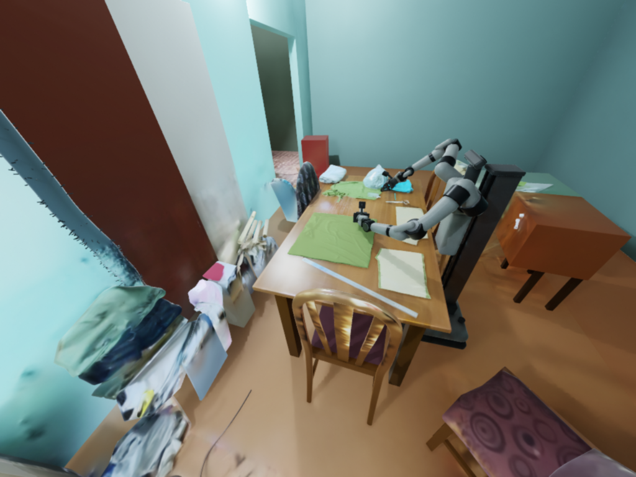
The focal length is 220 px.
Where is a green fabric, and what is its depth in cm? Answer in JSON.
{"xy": [353, 186], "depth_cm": 197.9}
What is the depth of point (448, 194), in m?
0.947
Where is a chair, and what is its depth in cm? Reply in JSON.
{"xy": [479, 417], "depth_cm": 86.5}
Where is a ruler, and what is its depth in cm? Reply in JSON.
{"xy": [389, 302], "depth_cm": 96.1}
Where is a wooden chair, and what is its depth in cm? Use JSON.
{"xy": [349, 332], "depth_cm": 83.4}
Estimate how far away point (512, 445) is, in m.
0.796
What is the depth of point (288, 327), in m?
1.330
